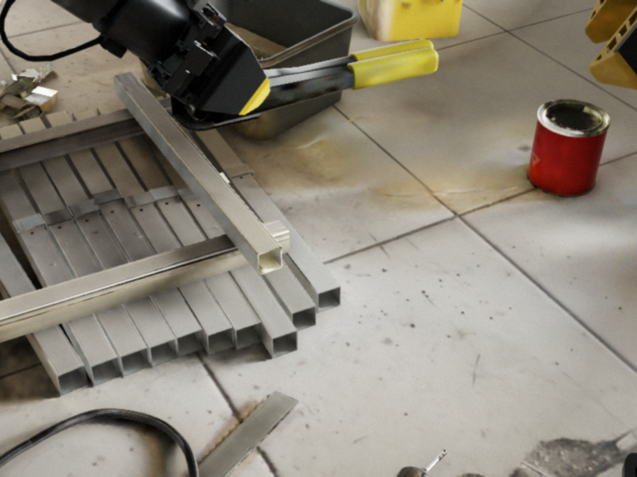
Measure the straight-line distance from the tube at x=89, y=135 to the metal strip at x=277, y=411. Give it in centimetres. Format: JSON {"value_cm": 39.7}
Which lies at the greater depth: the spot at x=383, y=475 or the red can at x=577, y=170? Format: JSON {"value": "red can at x=577, y=170"}
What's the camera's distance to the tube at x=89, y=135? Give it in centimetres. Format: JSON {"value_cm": 95.4}
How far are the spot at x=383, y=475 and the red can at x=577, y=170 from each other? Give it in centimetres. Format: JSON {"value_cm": 40.7}
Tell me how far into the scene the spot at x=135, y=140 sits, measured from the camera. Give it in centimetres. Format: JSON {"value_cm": 97.7}
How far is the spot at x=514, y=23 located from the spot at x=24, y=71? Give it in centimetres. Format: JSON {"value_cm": 64.4}
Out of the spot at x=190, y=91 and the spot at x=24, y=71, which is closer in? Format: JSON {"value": "spot at x=190, y=91"}
